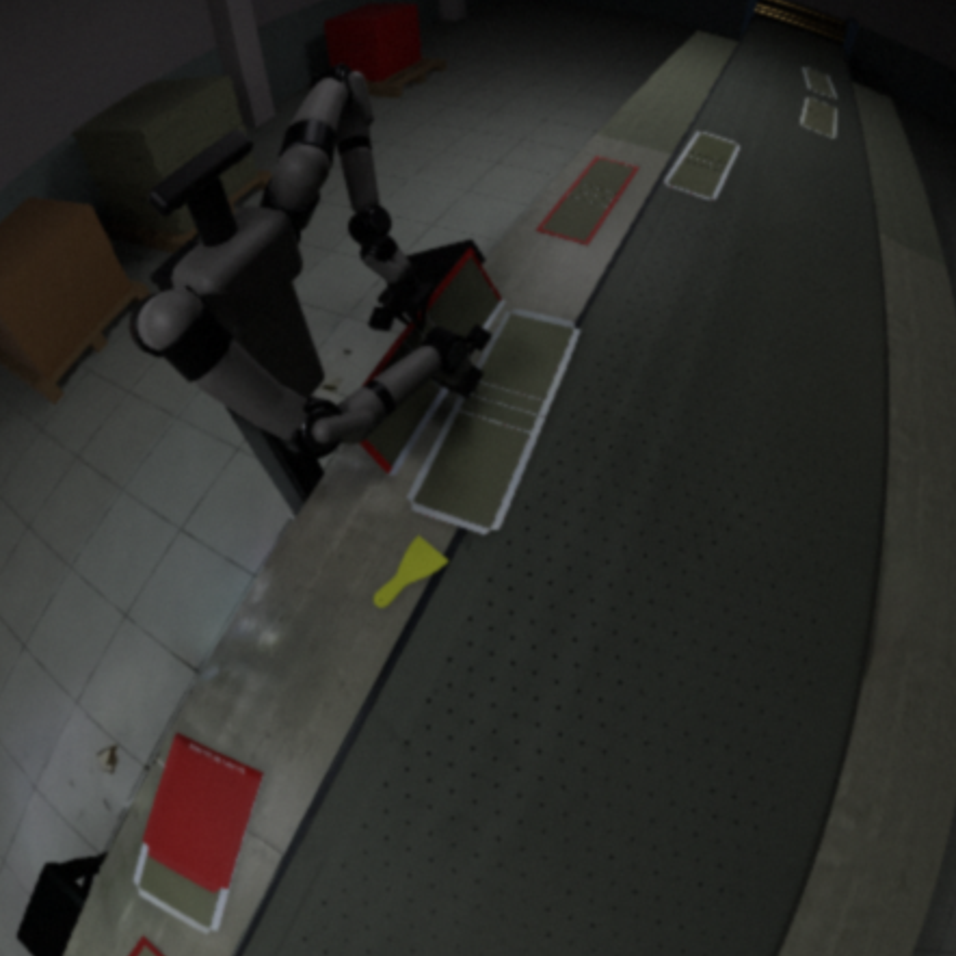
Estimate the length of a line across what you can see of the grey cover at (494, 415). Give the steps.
Actual size ≈ 18.9 cm
Edges: (456, 400), (538, 434)
Size in pixels = √((538 − 456)² + (434 − 400)²) = 89 px
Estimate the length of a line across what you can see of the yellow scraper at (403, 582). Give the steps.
Actual size ≈ 14.4 cm
Edges: (383, 607), (433, 547)
Size in pixels = √((433 − 383)² + (607 − 547)²) = 78 px
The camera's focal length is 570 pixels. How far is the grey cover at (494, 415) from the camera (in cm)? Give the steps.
Depth = focal length × actual size ÷ size in pixels = 570 × 18.9 ÷ 89 = 121.0 cm
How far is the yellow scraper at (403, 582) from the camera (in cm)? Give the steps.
Depth = focal length × actual size ÷ size in pixels = 570 × 14.4 ÷ 78 = 105.2 cm
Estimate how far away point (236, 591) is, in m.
1.778
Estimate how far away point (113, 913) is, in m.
0.616
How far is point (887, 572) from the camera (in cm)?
101.7
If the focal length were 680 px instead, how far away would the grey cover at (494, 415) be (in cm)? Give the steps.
Depth = focal length × actual size ÷ size in pixels = 680 × 18.9 ÷ 89 = 144.4 cm
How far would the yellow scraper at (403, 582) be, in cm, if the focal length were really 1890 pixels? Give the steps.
Depth = focal length × actual size ÷ size in pixels = 1890 × 14.4 ÷ 78 = 348.9 cm
